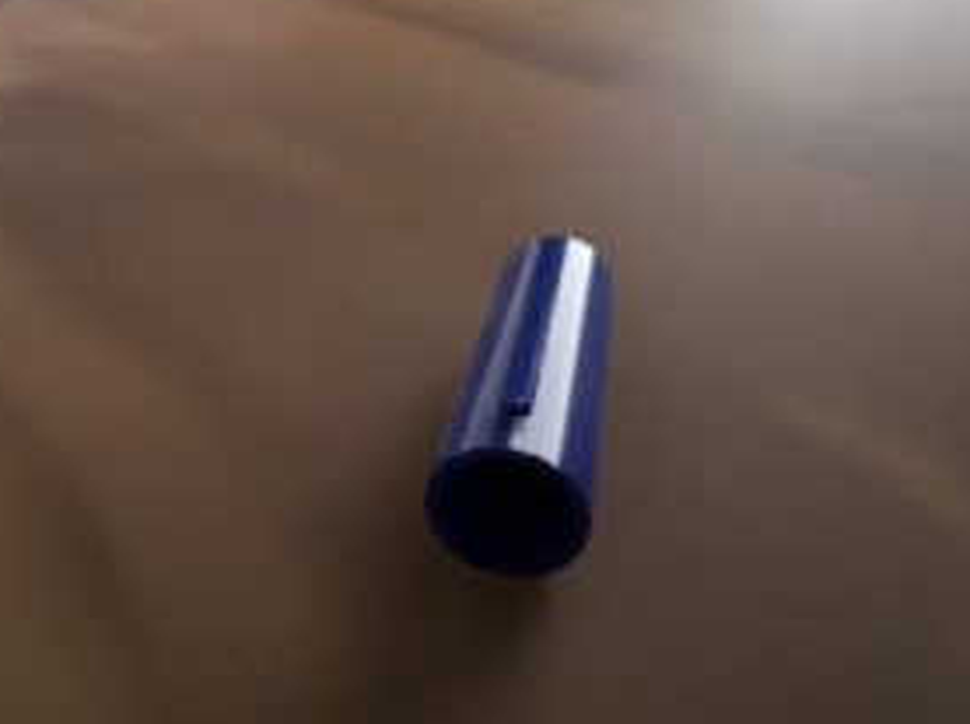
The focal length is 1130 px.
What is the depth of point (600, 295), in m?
0.122
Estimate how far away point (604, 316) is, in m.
0.120
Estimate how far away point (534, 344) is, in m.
0.106
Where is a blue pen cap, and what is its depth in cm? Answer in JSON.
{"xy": [513, 526], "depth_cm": 10.6}
